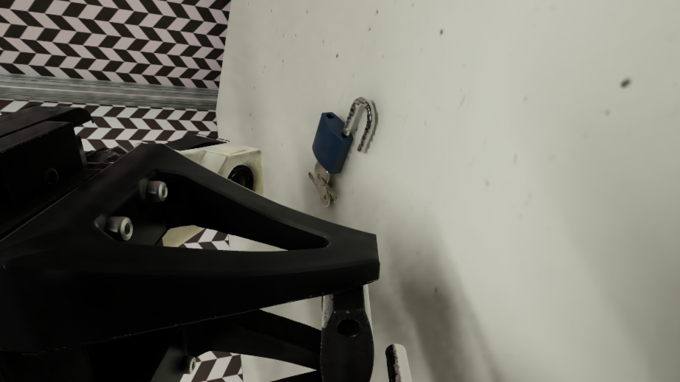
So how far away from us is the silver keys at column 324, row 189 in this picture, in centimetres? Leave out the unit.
24.0
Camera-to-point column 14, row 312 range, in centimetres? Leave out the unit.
7.5
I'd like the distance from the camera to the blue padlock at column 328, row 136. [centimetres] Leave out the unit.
21.4
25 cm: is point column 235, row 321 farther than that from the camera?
nope
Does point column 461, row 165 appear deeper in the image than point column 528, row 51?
yep
